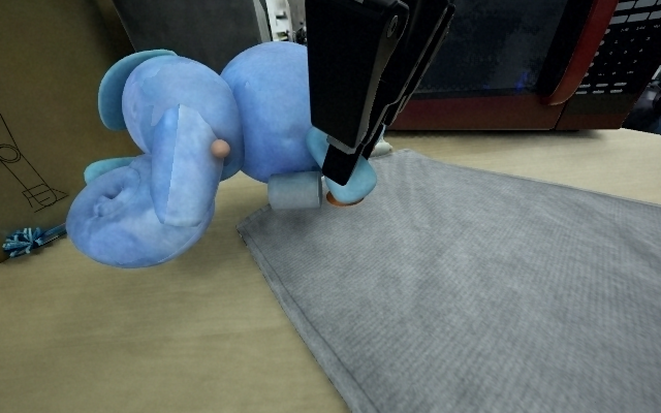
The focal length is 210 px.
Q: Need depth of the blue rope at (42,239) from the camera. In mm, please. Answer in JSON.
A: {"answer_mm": 267}
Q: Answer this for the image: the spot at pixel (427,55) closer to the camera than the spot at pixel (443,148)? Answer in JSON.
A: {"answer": true}
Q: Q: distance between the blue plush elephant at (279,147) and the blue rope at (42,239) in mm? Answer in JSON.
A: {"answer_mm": 348}
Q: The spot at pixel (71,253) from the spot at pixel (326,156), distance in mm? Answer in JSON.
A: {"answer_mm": 338}
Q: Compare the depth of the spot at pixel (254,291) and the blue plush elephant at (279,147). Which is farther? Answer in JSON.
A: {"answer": "spot at pixel (254,291)"}
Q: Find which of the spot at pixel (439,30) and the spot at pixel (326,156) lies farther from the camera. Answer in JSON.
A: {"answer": "spot at pixel (326,156)"}
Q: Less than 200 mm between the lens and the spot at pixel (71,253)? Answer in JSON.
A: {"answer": false}
